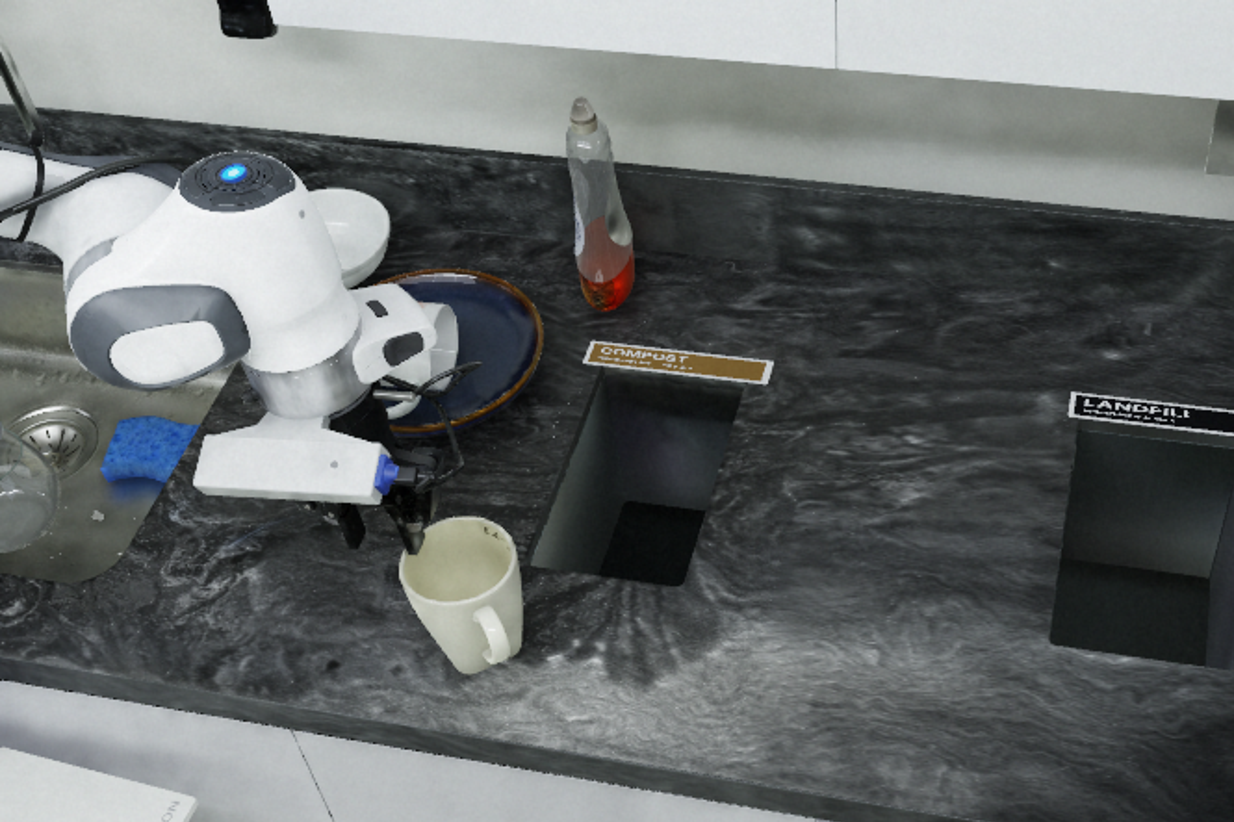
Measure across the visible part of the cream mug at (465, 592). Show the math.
True size ≈ 8.8 cm
Edges: (419, 616), (519, 566)
Size in pixels = √((519 - 419)² + (616 - 566)²) = 112 px
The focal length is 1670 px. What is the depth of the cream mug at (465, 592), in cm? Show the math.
Distance = focal length × true size / size in pixels = 1670 × 8.8 / 112 = 131.2 cm
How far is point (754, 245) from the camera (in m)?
1.68
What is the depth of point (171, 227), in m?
1.05
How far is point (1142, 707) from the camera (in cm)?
132.1
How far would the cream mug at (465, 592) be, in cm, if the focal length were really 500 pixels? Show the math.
Distance = focal length × true size / size in pixels = 500 × 8.8 / 112 = 39.3 cm
